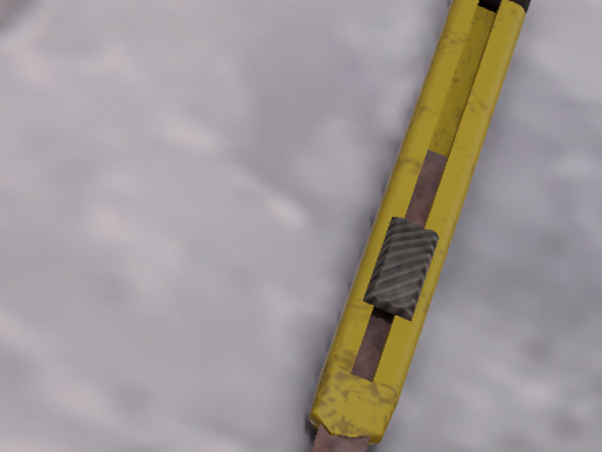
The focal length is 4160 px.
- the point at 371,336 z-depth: 71 cm
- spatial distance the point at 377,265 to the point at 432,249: 1 cm
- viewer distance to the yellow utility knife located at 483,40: 77 cm
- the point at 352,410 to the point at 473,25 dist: 10 cm
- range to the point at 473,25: 77 cm
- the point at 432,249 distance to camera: 72 cm
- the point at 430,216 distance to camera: 73 cm
